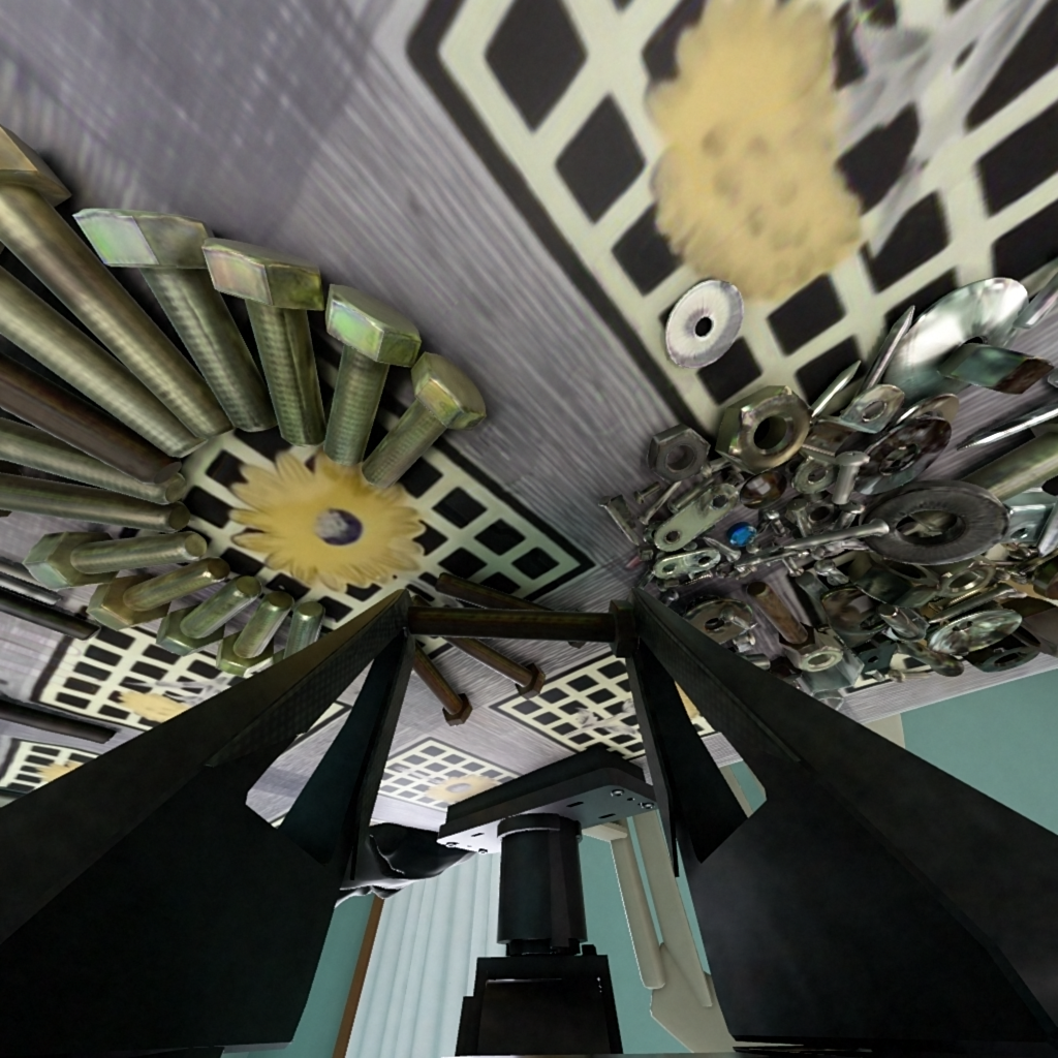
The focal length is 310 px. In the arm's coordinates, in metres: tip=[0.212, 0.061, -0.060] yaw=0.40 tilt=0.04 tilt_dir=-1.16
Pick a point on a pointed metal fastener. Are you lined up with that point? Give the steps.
Pointed metal fastener: at (1046, 415)
Going straight down, the gripper lands at: (519, 544)
Offset right in the picture ≈ 0.156 m
Offset up in the picture ≈ 0.052 m
Picture right, in the arm's axes = (cos(yaw), sin(yaw)) = (cos(0.40), sin(0.40)) = (0.921, 0.389)
Picture up, in the arm's axes = (-sin(yaw), cos(yaw)) = (-0.389, 0.921)
Move = offset right * picture right + offset up * picture up = 0.156 * (0.921, 0.389) + 0.052 * (-0.389, 0.921) = (0.123, 0.109) m
New position = tip + move = (0.212, 0.061) + (0.123, 0.109) = (0.335, 0.170) m
Length of the move = sqrt(0.123^2 + 0.109^2) = 0.164 m
Lined up (within 0.02 m)? 0.164 >= 0.02, so no
